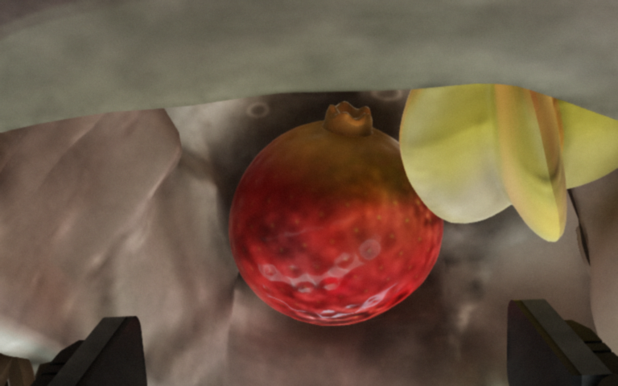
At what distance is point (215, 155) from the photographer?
9.46 inches

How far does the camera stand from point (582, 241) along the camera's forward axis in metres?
0.214

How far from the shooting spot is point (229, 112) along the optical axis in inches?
9.35

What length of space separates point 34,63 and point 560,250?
0.649 ft

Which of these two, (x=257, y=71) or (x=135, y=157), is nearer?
(x=257, y=71)

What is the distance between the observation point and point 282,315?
25.9 centimetres

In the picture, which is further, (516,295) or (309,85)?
(516,295)

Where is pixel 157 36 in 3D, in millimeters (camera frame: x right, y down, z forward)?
(-15, -15, 63)

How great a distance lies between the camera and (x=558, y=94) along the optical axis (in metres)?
0.078

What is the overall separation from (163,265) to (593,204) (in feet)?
0.460

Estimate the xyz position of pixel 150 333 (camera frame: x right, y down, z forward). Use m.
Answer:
(-0.051, 0.045, 0.210)

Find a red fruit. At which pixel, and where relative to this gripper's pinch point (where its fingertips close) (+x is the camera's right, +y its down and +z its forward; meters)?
(331,210), offset (0.003, -0.028, 0.050)

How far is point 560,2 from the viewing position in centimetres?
6.5

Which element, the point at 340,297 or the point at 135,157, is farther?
the point at 340,297

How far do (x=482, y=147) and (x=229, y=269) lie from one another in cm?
10.6

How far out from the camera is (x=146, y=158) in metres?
0.185

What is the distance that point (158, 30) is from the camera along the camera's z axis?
0.063 meters
